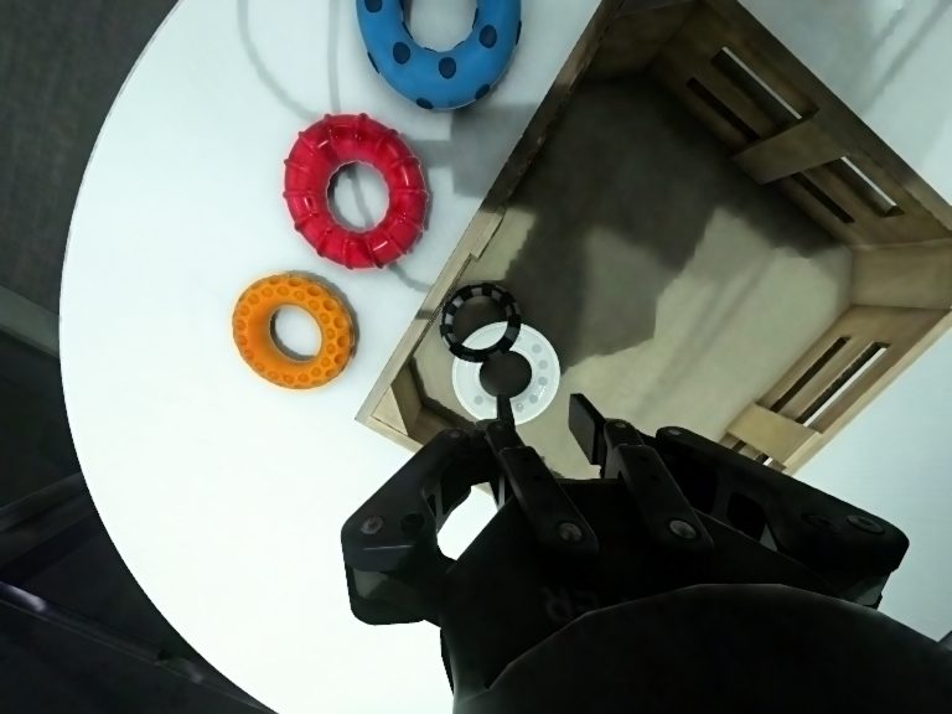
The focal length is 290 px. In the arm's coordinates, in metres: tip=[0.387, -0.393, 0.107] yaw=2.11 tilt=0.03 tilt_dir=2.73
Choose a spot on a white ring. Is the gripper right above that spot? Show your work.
White ring: at (534, 393)
Going straight down, the gripper lands at: (519, 368)
Gap right in the picture ≈ 0.008 m
Gap up in the picture ≈ -0.013 m
Picture right, in the arm's axes = (cos(yaw), sin(yaw)) = (cos(2.11), sin(2.11)) = (-0.513, 0.858)
Picture up, in the arm's axes = (-sin(yaw), cos(yaw)) = (-0.858, -0.513)
Move = gap right × picture right + gap up × picture up = 0.008 × (-0.513, 0.858) + (-0.013) × (-0.858, -0.513) = (0.007, 0.014) m
Target = tip + move = (0.387, -0.393) + (0.007, 0.014) = (0.394, -0.379) m
Length of the move = √(0.007² + 0.014²) = 0.016 m
Lined up (within 0.02 m)? 0.016 < 0.02, so yes
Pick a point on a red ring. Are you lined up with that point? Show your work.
Red ring: at (405, 208)
Going straight down, the gripper lands at: (519, 368)
Gap right in the picture ≈ -0.079 m
Gap up in the picture ≈ 0.117 m
Picture right, in the arm's axes = (cos(yaw), sin(yaw)) = (cos(2.11), sin(2.11)) = (-0.513, 0.858)
Picture up, in the arm's axes = (-sin(yaw), cos(yaw)) = (-0.858, -0.513)
Move = gap right × picture right + gap up × picture up = -0.079 × (-0.513, 0.858) + 0.117 × (-0.858, -0.513) = (-0.060, -0.128) m
Target = tip + move = (0.387, -0.393) + (-0.060, -0.128) = (0.327, -0.521) m
Length of the move = √((-0.060)² + (-0.128)²) = 0.141 m
Lined up (within 0.02 m)? 0.141 ≥ 0.02, so no
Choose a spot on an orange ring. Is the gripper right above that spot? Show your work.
Orange ring: at (277, 368)
Going straight down, the gripper lands at: (519, 368)
Gap right in the picture ≈ -0.186 m
Gap up in the picture ≈ 0.011 m
Picture right, in the arm's axes = (cos(yaw), sin(yaw)) = (cos(2.11), sin(2.11)) = (-0.513, 0.858)
Picture up, in the arm's axes = (-sin(yaw), cos(yaw)) = (-0.858, -0.513)
Move = gap right × picture right + gap up × picture up = -0.186 × (-0.513, 0.858) + 0.011 × (-0.858, -0.513) = (0.086, -0.165) m
Target = tip + move = (0.387, -0.393) + (0.086, -0.165) = (0.473, -0.558) m
Length of the move = √(0.086² + (-0.165)²) = 0.186 m
Lined up (within 0.02 m)? 0.186 ≥ 0.02, so no
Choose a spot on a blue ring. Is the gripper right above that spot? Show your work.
Blue ring: at (439, 77)
Going straight down, the gripper lands at: (519, 368)
Gap right in the picture ≈ -0.053 m
Gap up in the picture ≈ 0.188 m
Picture right, in the arm's axes = (cos(yaw), sin(yaw)) = (cos(2.11), sin(2.11)) = (-0.513, 0.858)
Picture up, in the arm's axes = (-sin(yaw), cos(yaw)) = (-0.858, -0.513)
Move = gap right × picture right + gap up × picture up = -0.053 × (-0.513, 0.858) + 0.188 × (-0.858, -0.513) = (-0.134, -0.142) m
Target = tip + move = (0.387, -0.393) + (-0.134, -0.142) = (0.253, -0.535) m
Length of the move = √((-0.134)² + (-0.142)²) = 0.195 m
Lined up (within 0.02 m)? 0.195 ≥ 0.02, so no
